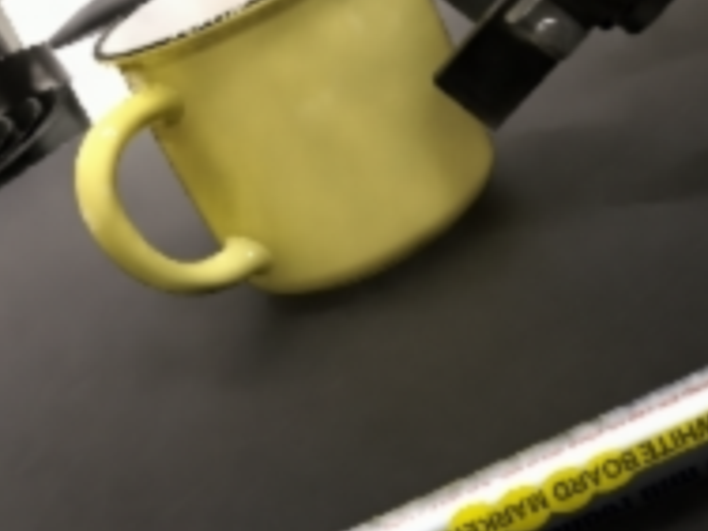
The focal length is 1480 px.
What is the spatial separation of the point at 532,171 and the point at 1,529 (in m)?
0.180

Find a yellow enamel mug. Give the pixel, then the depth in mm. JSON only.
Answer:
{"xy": [340, 103], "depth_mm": 390}

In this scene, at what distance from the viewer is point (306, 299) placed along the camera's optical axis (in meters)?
0.427

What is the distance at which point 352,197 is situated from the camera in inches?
15.74

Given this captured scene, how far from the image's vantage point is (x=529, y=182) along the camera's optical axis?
427 millimetres

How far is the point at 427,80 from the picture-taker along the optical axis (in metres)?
0.404

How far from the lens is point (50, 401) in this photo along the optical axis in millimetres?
449

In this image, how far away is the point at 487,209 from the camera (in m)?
0.424

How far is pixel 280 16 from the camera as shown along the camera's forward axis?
1.248 feet

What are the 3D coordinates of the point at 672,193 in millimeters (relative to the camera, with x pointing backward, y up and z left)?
(-378, 18, -80)

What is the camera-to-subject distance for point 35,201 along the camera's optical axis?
665 millimetres

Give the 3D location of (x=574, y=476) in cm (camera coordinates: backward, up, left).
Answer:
(-26.3, -3.7, -3.9)
